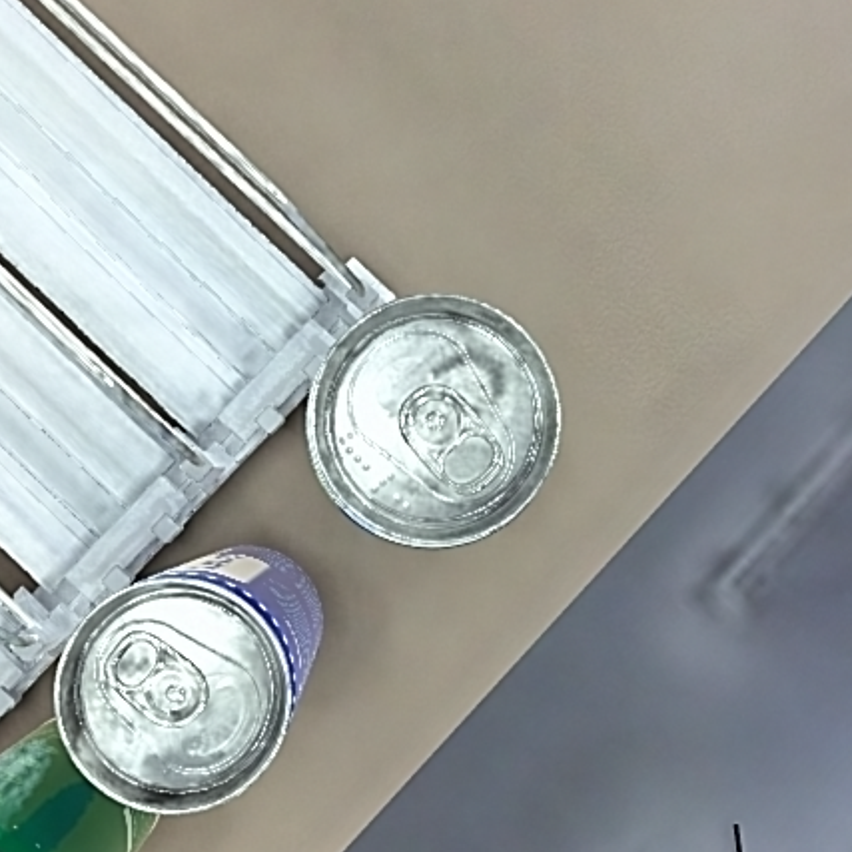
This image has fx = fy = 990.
The depth of the blue water can near (x=156, y=705) is 0.219 m.
The real width of the soda can near (x=427, y=429) is roughly 0.055 m.
The width across the blue water can near (x=156, y=705) works out to 0.051 m.
